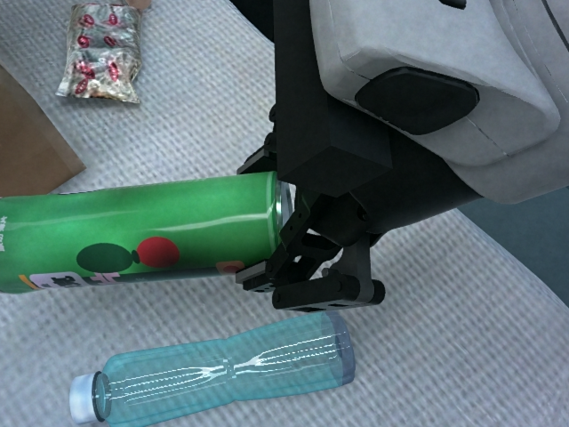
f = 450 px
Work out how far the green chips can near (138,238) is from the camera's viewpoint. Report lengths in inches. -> 10.8
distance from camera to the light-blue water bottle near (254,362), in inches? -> 14.1
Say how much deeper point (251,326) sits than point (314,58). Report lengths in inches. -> 11.4
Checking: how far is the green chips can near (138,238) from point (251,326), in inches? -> 7.4
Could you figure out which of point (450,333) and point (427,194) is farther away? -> point (450,333)
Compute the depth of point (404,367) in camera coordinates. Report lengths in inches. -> 16.7
